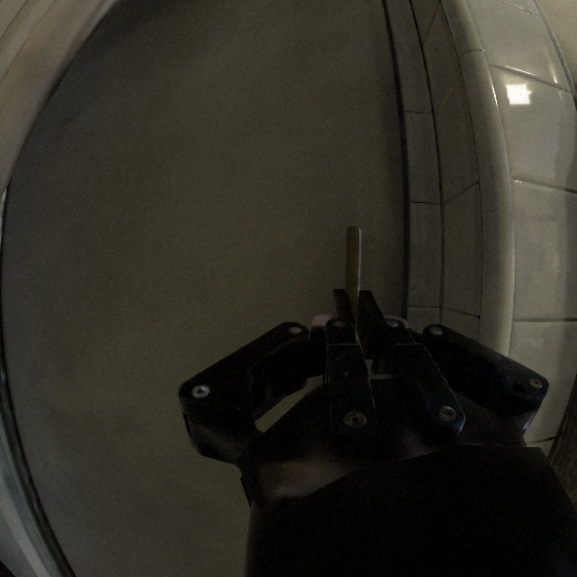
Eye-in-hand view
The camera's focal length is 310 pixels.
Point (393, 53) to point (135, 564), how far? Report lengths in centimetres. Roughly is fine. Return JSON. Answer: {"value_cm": 61}
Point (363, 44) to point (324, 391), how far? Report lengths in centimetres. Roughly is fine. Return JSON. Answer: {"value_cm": 22}
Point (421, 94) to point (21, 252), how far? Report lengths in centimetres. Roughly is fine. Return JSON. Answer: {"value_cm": 55}
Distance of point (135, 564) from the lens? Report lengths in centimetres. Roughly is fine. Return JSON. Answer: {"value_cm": 28}
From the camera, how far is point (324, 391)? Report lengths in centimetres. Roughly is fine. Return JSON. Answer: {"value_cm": 9}
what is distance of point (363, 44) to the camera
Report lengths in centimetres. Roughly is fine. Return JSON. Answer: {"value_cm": 17}
